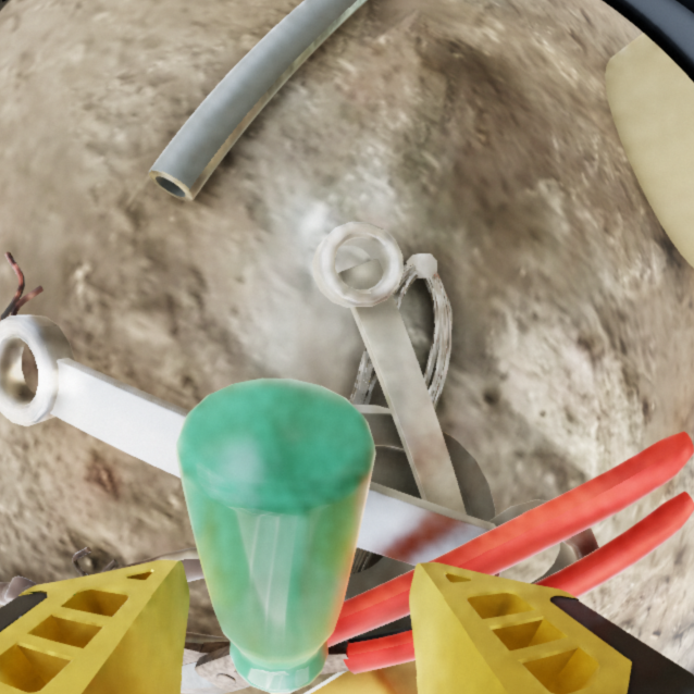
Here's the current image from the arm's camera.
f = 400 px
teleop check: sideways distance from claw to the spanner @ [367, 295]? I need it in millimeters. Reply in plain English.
To be in line with the spanner @ [367, 295], the fingertips should slide 21 mm to the right.

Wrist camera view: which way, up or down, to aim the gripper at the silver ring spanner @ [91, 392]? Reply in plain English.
Per the wrist feed, pointing the jaws at the silver ring spanner @ [91, 392] needs a move up.

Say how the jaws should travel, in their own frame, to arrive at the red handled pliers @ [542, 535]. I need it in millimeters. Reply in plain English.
Reaching the red handled pliers @ [542, 535] means the fingers travel 66 mm to the right, 3 mm up and 5 mm forward.

